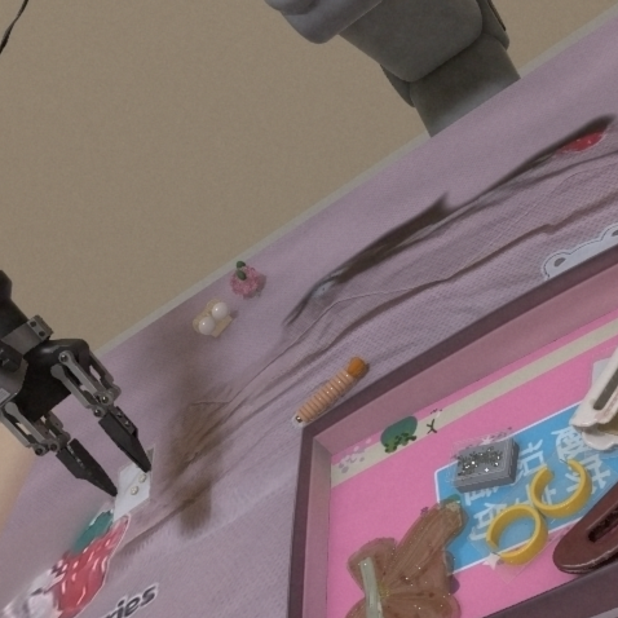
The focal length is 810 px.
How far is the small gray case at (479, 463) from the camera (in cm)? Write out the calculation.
Physical size ≈ 5.0 cm
Edge pixels: (447, 470), (520, 455)
Apparent size = √((520 - 447)² + (470 - 455)²) = 75 px
Depth = focal length · physical size / apparent size = 810 · 5.0 / 75 = 54.0 cm
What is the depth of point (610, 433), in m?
0.493
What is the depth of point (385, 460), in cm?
62.4
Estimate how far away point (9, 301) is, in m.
0.642
